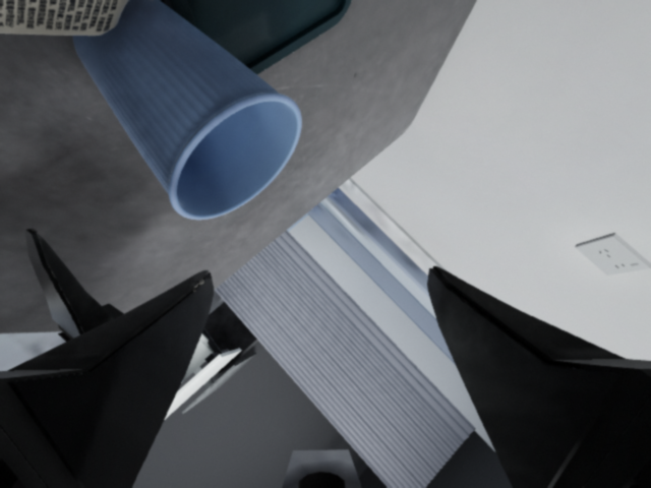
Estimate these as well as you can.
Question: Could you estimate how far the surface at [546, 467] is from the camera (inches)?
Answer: It's about 2.9 inches away.

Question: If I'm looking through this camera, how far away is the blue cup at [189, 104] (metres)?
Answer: Roughly 0.130 metres.

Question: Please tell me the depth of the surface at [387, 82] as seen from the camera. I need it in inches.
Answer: Approximately 19.6 inches.

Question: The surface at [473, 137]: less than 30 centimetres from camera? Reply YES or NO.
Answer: NO

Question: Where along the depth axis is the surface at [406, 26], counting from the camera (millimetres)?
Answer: 406 millimetres.

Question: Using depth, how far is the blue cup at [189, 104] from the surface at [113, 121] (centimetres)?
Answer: Roughly 12.8 centimetres.

